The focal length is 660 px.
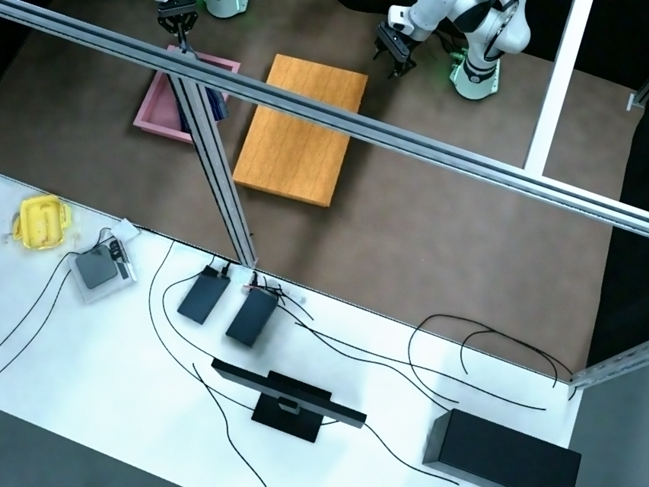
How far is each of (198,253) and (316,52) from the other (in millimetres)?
939

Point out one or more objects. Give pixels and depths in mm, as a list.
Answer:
- screen (300, 400): 1900 mm
- power supply (194, 304): 2245 mm
- computer (472, 454): 1793 mm
- weighing scale (116, 283): 2280 mm

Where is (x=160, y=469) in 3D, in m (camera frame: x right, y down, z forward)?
(-0.516, 0.715, 2.103)

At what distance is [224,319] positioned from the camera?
2268 mm

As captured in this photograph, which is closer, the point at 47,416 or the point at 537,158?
the point at 537,158

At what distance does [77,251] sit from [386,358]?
1.14 m

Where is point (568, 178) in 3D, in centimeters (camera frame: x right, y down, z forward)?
(90.1, -24.0, 244.3)

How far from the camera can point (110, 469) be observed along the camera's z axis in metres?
2.79

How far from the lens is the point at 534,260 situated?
7.658 ft

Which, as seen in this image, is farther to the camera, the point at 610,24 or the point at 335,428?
the point at 610,24

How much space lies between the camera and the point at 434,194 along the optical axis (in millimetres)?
2422

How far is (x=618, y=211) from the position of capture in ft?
3.60

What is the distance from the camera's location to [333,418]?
2.03 meters

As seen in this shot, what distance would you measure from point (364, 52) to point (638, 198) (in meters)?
1.16

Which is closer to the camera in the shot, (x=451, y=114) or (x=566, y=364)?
(x=566, y=364)

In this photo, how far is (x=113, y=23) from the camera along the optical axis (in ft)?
8.80

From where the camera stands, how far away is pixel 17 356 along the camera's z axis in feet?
7.31

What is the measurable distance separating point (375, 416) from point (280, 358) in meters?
0.37
